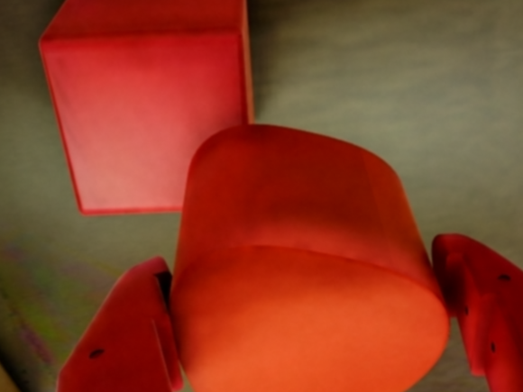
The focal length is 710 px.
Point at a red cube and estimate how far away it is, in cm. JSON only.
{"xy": [101, 59], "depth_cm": 12.6}
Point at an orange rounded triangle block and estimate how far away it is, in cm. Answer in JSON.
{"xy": [269, 328], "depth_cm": 9.3}
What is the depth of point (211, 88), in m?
0.13
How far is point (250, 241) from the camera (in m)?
0.09
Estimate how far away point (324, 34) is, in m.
0.16
